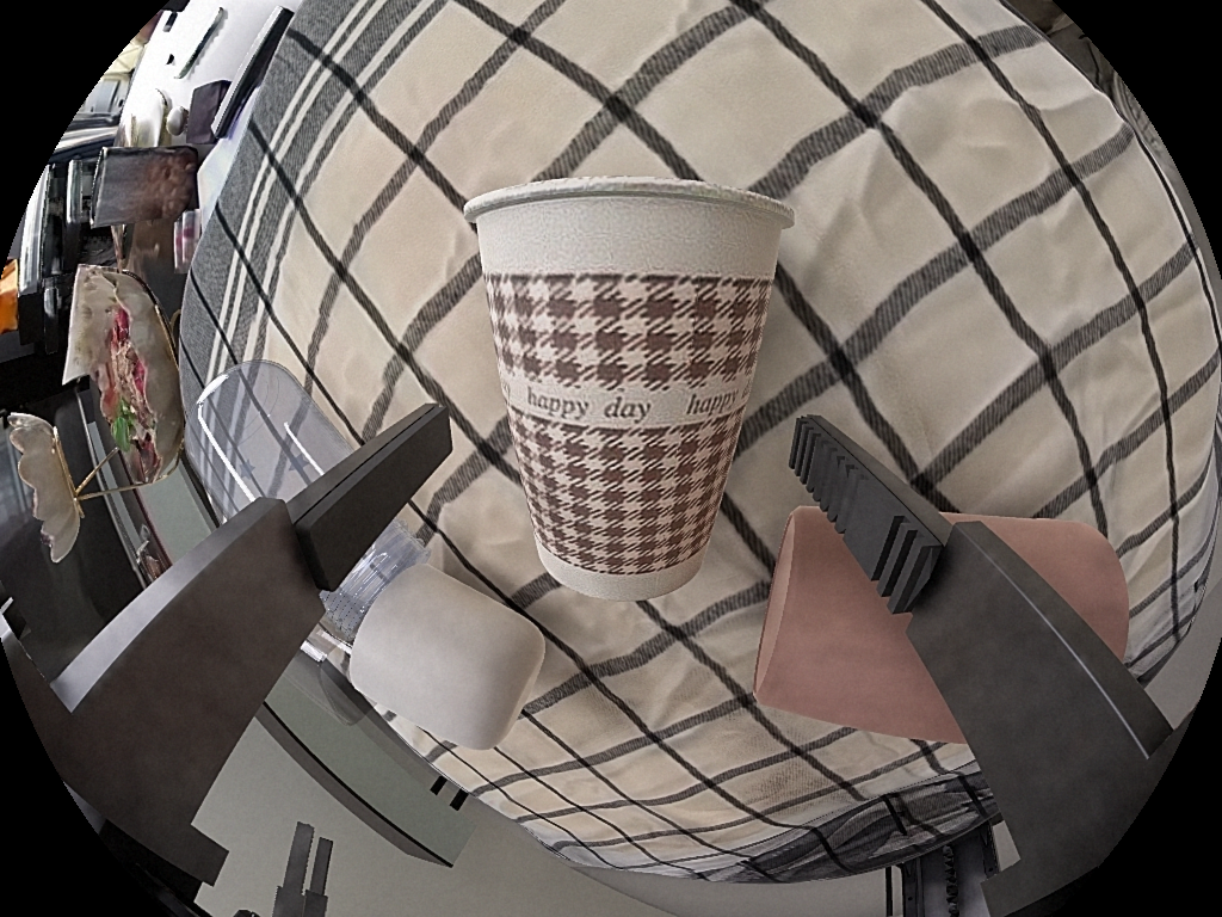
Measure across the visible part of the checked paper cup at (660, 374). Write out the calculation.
Physical span ≈ 5.4 cm
Opposite edges: (506, 408), (758, 354)
Apparent span = √((758 − 506)² + (408 − 354)²) = 258 px
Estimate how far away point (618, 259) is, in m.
0.064
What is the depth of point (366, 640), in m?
0.136
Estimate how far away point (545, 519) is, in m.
0.102
